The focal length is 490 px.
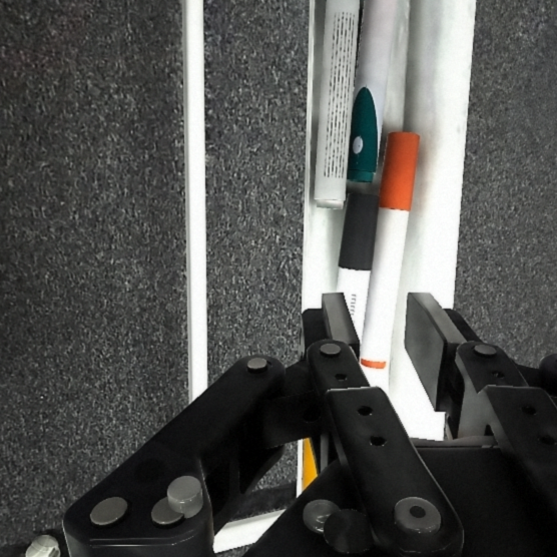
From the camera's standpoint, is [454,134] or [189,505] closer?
[189,505]

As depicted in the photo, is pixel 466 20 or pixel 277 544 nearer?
pixel 277 544

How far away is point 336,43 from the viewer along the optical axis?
248 mm

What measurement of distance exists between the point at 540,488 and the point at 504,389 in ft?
0.090

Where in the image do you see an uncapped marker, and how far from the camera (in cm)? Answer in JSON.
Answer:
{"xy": [378, 11], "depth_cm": 25.4}

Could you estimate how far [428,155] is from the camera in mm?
278

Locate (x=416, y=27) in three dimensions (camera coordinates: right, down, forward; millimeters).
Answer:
(79, -144, 282)

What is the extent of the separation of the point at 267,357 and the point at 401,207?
0.179m

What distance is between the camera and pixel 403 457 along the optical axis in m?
0.079

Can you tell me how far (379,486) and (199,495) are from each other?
0.091 feet

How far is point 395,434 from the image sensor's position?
8.5cm

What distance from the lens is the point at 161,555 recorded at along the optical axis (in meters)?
0.072

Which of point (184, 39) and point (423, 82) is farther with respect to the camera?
point (184, 39)

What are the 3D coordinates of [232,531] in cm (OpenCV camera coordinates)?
(-9.8, 54.9, 105.4)

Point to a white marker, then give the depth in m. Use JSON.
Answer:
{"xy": [340, 38], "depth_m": 0.247}

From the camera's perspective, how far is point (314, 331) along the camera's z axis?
0.143m

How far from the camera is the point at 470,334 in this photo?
14.2cm

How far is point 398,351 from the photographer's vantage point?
1.023 ft

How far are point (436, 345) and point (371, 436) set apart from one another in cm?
5.8
